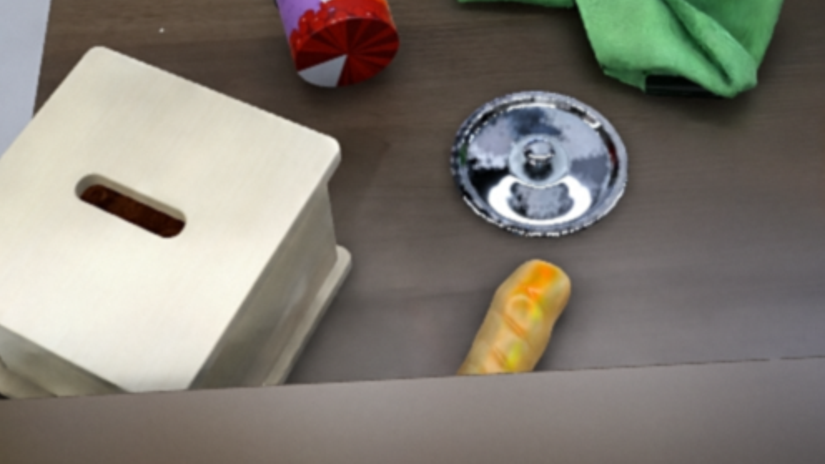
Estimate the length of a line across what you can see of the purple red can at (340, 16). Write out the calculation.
Physical size ≈ 6.2 cm
Opposite edges: (286, 35), (387, 1)
Size in pixels = sqrt((387 - 286)^2 + (35 - 1)^2) = 107 px
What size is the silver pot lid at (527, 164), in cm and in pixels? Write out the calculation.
Physical size ≈ 9.8 cm
Opposite edges: (451, 164), (628, 164)
Size in pixels = 628 - 451 = 177 px
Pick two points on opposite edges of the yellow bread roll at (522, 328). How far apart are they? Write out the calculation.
Physical size ≈ 3.3 cm
Opposite edges: (487, 311), (548, 341)
Size in pixels = sqrt((548 - 487)^2 + (341 - 311)^2) = 68 px
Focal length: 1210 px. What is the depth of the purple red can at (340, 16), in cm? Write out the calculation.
Distance from the camera = focal length * physical size / size in pixels = 1210 * 6.2 / 107 = 70.1 cm
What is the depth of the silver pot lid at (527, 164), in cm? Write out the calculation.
Distance from the camera = focal length * physical size / size in pixels = 1210 * 9.8 / 177 = 67.0 cm
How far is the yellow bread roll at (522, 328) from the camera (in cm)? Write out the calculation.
Distance from the camera = focal length * physical size / size in pixels = 1210 * 3.3 / 68 = 58.7 cm
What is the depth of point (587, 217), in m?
0.656
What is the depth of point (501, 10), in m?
0.757
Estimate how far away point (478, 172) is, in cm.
68.3
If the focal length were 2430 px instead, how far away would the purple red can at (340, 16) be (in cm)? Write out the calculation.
Distance from the camera = focal length * physical size / size in pixels = 2430 * 6.2 / 107 = 140.8 cm
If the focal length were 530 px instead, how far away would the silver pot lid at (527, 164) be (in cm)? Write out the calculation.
Distance from the camera = focal length * physical size / size in pixels = 530 * 9.8 / 177 = 29.3 cm
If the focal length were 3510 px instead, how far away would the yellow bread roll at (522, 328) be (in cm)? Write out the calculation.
Distance from the camera = focal length * physical size / size in pixels = 3510 * 3.3 / 68 = 170.3 cm
